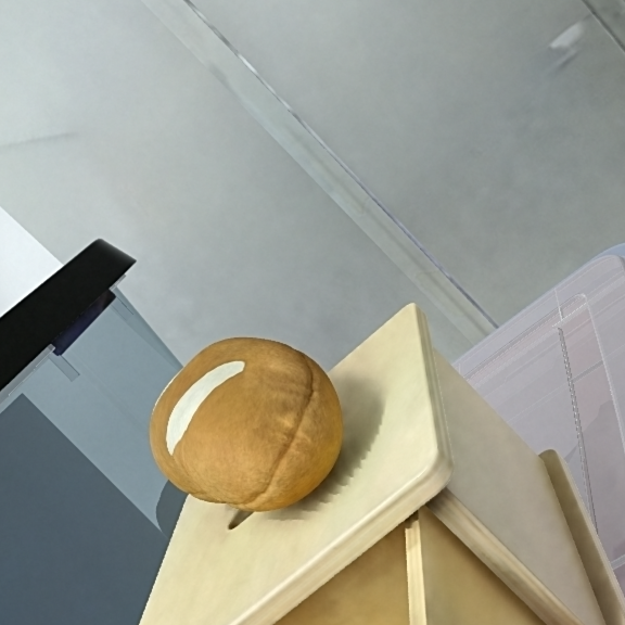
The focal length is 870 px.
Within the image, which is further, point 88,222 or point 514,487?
point 88,222

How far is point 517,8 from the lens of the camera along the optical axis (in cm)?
118.4

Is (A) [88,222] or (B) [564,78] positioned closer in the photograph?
(B) [564,78]

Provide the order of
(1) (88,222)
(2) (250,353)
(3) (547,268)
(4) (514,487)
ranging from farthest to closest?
(1) (88,222), (3) (547,268), (4) (514,487), (2) (250,353)

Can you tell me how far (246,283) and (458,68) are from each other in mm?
487

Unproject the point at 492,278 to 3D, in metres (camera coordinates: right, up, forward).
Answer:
(0.285, 0.054, 1.365)

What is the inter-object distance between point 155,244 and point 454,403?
114.0 centimetres

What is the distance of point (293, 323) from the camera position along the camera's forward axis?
4.792ft

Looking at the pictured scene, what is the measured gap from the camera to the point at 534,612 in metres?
0.291

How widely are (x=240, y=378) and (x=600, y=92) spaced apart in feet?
3.500

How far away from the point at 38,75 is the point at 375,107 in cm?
52.0

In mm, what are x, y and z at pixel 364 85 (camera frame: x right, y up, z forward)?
(76, 335, 1268)

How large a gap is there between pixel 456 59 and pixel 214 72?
35.9 centimetres

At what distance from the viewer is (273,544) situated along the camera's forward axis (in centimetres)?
30.6

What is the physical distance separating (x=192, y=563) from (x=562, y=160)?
1053 millimetres

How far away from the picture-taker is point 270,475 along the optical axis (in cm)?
28.6

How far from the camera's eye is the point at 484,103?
4.099 feet

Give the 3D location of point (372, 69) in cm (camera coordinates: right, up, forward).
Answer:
(8.8, 35.5, 125.7)

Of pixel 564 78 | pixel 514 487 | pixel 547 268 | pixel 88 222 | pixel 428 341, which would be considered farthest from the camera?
pixel 88 222

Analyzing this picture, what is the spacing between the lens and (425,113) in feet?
4.168

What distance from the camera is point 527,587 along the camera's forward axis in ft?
0.924

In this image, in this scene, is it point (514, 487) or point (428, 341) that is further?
point (428, 341)

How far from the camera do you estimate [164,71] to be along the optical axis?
1.312 metres
